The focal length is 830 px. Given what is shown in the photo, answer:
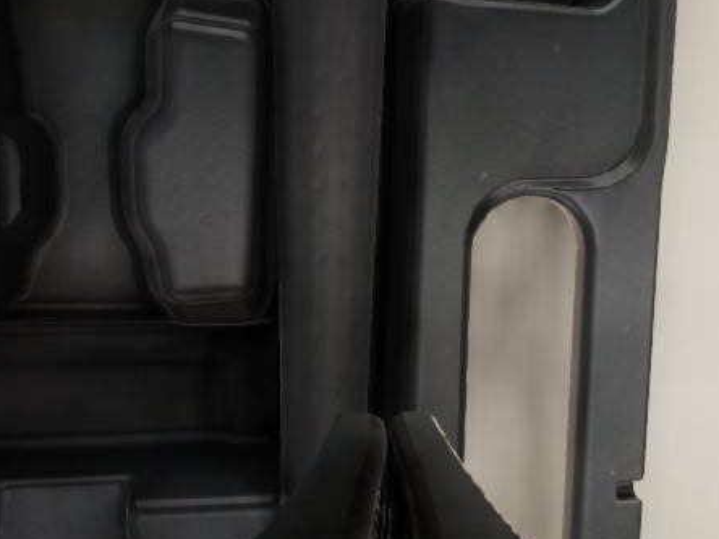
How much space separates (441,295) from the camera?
5.97 inches

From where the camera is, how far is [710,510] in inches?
7.74

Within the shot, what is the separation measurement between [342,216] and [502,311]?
5.4 cm

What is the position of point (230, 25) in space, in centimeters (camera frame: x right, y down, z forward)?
(-2.2, -4.3, 14.4)

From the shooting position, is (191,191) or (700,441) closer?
(191,191)

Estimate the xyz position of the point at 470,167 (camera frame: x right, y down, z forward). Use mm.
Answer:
(20, -19, 149)

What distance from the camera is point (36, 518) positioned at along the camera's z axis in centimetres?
15.4

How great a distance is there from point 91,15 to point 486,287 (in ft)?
0.317

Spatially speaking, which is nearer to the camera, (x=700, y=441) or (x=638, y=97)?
(x=638, y=97)

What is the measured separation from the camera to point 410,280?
0.499ft

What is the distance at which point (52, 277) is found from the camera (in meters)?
0.159

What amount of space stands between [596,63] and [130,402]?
0.364 feet

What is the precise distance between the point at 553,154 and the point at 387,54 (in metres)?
0.038

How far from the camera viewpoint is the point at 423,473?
10.0cm

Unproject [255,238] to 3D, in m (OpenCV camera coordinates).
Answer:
(-0.019, -0.005, 0.147)

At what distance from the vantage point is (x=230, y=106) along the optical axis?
0.465ft

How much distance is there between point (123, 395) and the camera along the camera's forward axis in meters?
0.166

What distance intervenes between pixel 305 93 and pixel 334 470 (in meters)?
0.069

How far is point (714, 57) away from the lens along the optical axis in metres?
0.182

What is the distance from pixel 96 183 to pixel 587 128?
0.305 ft

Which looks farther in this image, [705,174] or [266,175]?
[705,174]
